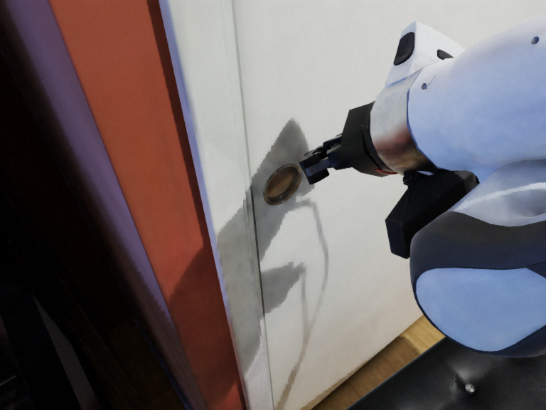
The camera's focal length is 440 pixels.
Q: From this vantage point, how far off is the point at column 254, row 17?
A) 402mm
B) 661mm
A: A) 402mm
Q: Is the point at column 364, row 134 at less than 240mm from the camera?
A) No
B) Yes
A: A) No
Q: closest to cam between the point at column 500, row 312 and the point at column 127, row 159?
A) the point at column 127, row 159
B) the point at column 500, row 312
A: B) the point at column 500, row 312
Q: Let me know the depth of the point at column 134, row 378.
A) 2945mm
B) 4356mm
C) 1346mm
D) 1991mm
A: C) 1346mm
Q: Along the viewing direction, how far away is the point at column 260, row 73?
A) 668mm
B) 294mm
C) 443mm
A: C) 443mm
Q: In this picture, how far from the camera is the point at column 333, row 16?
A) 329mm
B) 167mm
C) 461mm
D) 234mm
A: C) 461mm
